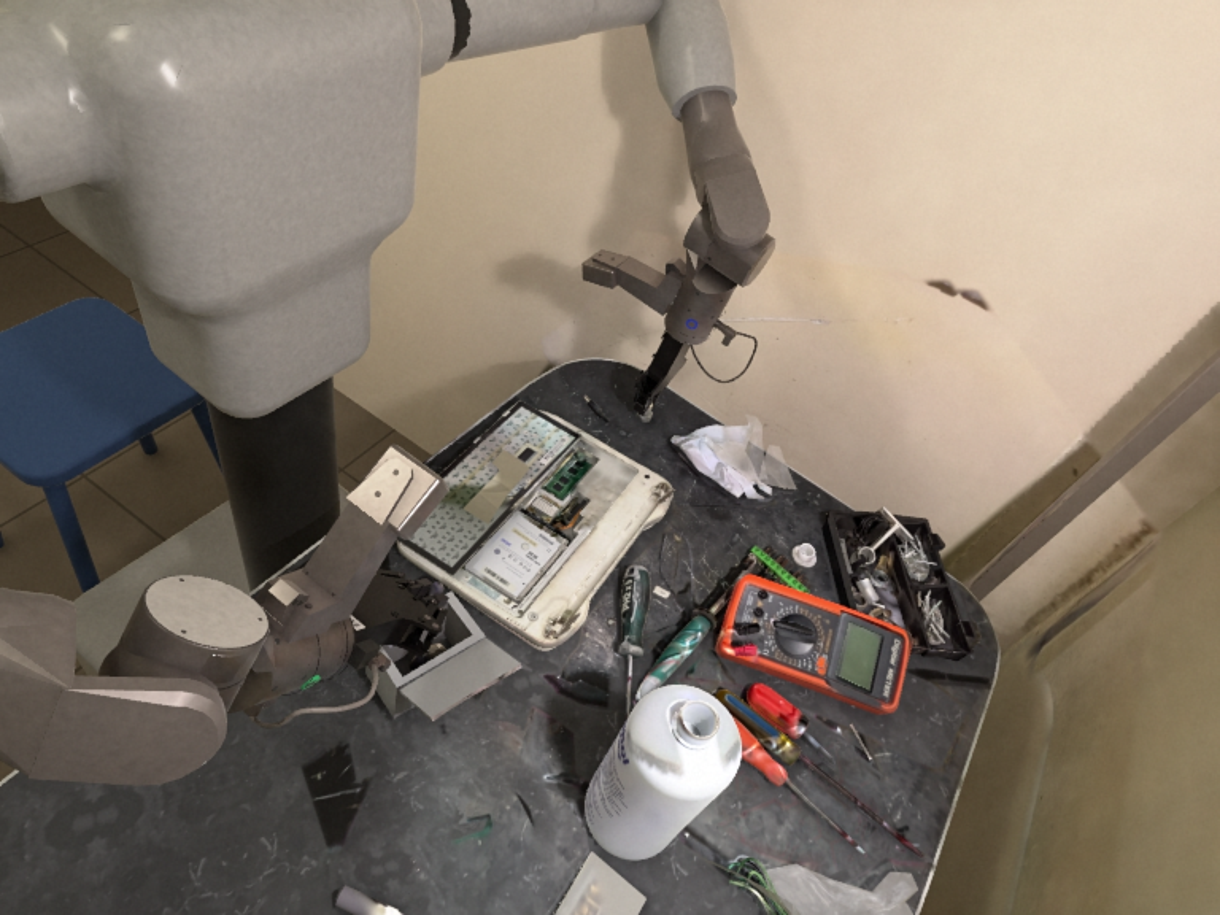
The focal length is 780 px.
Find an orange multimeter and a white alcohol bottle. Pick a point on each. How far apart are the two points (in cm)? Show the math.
Orange multimeter: at (810, 645), depth ≈ 82.4 cm
White alcohol bottle: at (650, 788), depth ≈ 57.0 cm
Offset across the image ≈ 18.8 cm
Depth offset = 82.4 − 57.0 = 25.4 cm
Distance = √(offset across the image² + depth offset²) = √(18.8² + 25.4²) = 31.6 cm
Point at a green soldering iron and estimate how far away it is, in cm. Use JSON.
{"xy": [699, 625], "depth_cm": 83.5}
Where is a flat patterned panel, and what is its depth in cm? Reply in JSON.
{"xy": [505, 453], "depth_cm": 90.8}
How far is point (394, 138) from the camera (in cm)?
64.1
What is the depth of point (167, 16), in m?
0.467
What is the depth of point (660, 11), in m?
0.853
